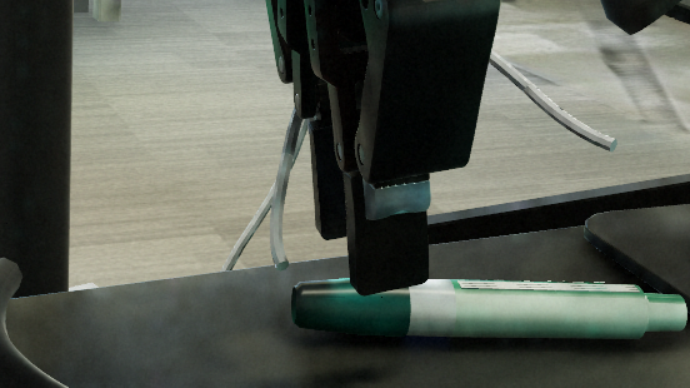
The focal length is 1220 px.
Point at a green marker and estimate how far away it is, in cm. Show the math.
Location: (583, 307)
Edges: (411, 307), (687, 310)
Apparent span = sqrt((687 - 411)^2 + (310 - 307)^2) = 276 px
Real span ≈ 8.8 cm
Distance from the camera = focal length * real span / apparent span = 1220 * 8.8 / 276 = 38.9 cm
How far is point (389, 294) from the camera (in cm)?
36.6
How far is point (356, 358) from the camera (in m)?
0.361
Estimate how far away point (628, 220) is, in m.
0.462
